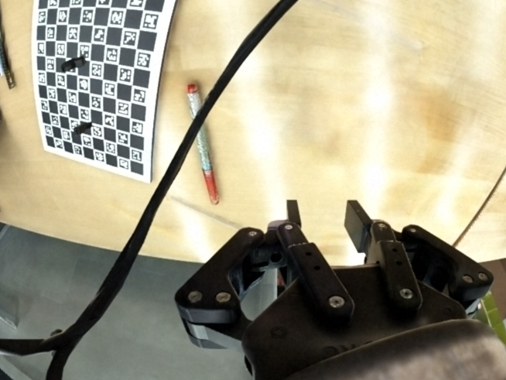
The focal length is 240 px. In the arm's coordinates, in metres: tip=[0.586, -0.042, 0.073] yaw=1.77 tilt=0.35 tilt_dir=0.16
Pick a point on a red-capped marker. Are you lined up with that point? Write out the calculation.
Red-capped marker: at (212, 185)
Spot straight below the gripper: (306, 136)
Gap right in the picture ≈ -0.111 m
Gap up in the picture ≈ -0.059 m
Picture right, in the arm's axes = (cos(yaw), sin(yaw)) = (cos(1.77), sin(1.77)) = (-0.198, 0.980)
Picture up, in the arm's axes = (-sin(yaw), cos(yaw)) = (-0.980, -0.198)
Move = gap right × picture right + gap up × picture up = -0.111 × (-0.198, 0.980) + (-0.059) × (-0.980, -0.198) = (0.080, -0.097) m
Target = tip + move = (0.586, -0.042) + (0.080, -0.097) = (0.666, -0.139) m
Length of the move = √(0.080² + (-0.097)²) = 0.126 m
Lined up (within 0.02 m)? 0.126 ≥ 0.02, so no
